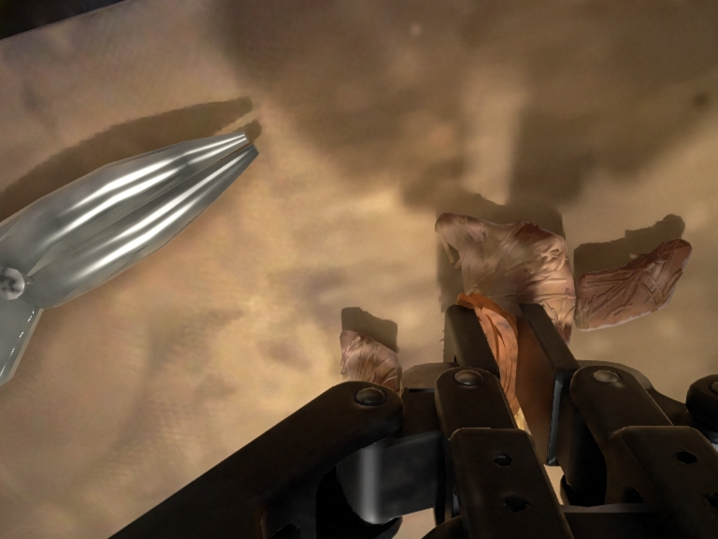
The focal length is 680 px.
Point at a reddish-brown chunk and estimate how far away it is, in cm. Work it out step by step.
Location: (605, 292)
Opposite edges: (576, 307), (685, 266)
Span in the image = sqrt((685 - 576)^2 + (307 - 266)^2) = 116 px
Real span: about 2.9 cm
Depth = focal length * real span / span in the image = 680 * 2.9 / 116 = 17.0 cm
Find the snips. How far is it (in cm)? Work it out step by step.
Location: (84, 222)
Opposite edges: (61, 187), (129, 267)
Span in the image = sqrt((129 - 61)^2 + (267 - 187)^2) = 105 px
Real span: about 2.5 cm
Depth = focal length * real span / span in the image = 680 * 2.5 / 105 = 16.2 cm
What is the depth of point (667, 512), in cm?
8.4
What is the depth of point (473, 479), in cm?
8.7
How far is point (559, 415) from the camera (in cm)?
13.0
